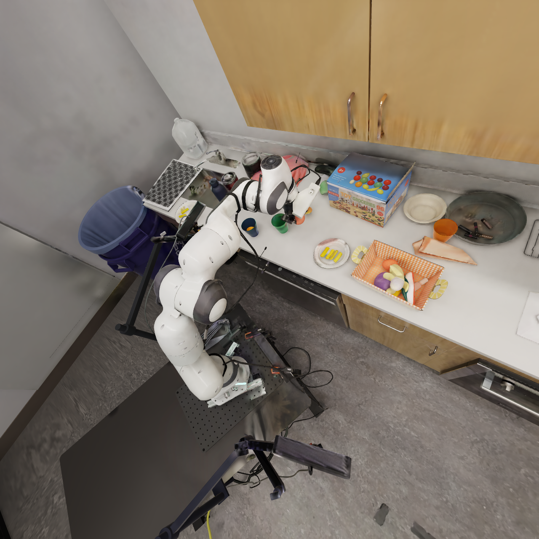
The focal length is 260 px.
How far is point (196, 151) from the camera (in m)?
1.761
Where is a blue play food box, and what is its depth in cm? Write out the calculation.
Pixel: (355, 187)
Opposite edges: (330, 176), (406, 196)
Span in pixels = √((406 − 330)² + (196 − 176)²) = 79 px
Real span ≈ 34.8 cm
Depth = focal length × real span ÷ span in pixels = 260 × 34.8 ÷ 79 = 114.5 cm
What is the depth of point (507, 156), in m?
0.575
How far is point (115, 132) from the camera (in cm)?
211.4
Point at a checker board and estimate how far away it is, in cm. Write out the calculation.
Pixel: (172, 188)
Opposite edges: (156, 206), (188, 163)
Span in pixels = √((188 − 156)² + (206 − 163)²) = 54 px
Real span ≈ 38.1 cm
Depth = focal length × real span ÷ span in pixels = 260 × 38.1 ÷ 54 = 183.4 cm
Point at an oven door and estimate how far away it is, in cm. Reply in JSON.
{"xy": [498, 397], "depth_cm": 119.1}
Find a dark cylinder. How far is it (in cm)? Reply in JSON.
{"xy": [245, 160], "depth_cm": 151.7}
